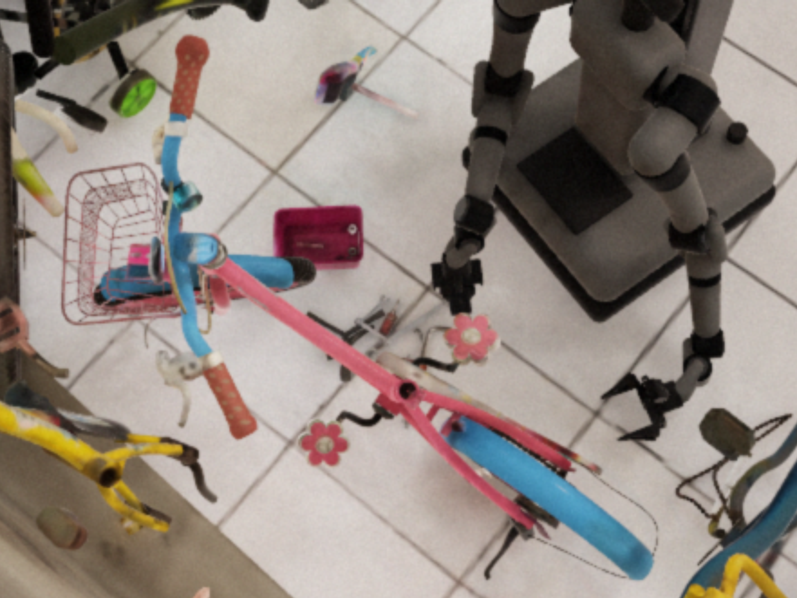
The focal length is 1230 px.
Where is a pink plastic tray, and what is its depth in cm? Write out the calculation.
Position in the image: (324, 223)
Edge pixels: (273, 240), (362, 236)
Size in pixels = √((362 - 273)² + (240 - 236)²) = 89 px
Actual size ≈ 19.6 cm
Depth = focal length × actual size / size in pixels = 1230 × 19.6 / 89 = 270.9 cm
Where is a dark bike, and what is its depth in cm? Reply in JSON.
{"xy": [127, 15], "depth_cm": 214.1}
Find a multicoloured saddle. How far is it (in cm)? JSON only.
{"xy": [344, 74], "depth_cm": 269.4}
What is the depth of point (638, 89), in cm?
206.8
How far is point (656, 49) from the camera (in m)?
2.04
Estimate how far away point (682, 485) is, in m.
2.45
